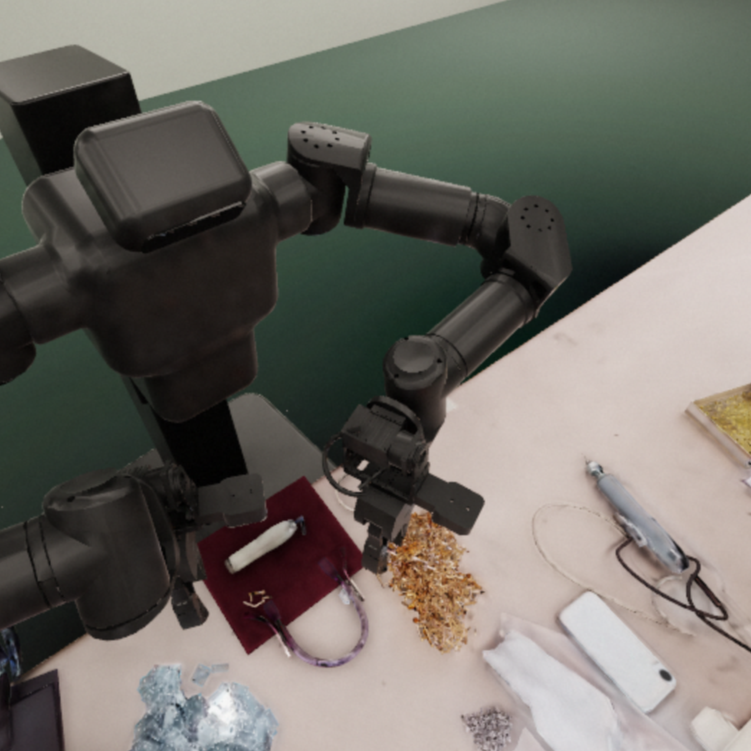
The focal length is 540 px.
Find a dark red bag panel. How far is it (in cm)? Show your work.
Location: (330, 558)
Edge pixels: (231, 628), (358, 548)
Span in pixels = √((358 − 231)² + (628 − 548)²) = 150 px
Physical span ≈ 22.0 cm
Depth = focal length × physical span ÷ span in pixels = 540 × 22.0 ÷ 150 = 79.2 cm
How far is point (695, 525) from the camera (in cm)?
86.5
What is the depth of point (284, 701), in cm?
71.5
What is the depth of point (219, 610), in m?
0.799
